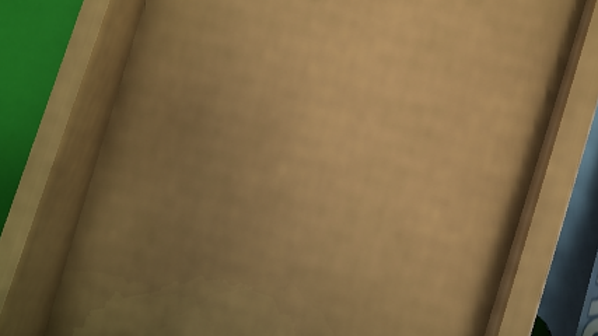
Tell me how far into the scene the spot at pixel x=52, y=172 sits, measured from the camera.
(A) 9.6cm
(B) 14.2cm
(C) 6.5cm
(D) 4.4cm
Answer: (B)
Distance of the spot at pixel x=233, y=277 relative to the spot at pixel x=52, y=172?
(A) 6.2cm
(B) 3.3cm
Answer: (B)
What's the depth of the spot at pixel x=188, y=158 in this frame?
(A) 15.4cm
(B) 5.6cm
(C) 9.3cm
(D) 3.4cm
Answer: (A)
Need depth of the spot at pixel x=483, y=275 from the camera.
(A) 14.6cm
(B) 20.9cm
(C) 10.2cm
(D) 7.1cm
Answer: (A)
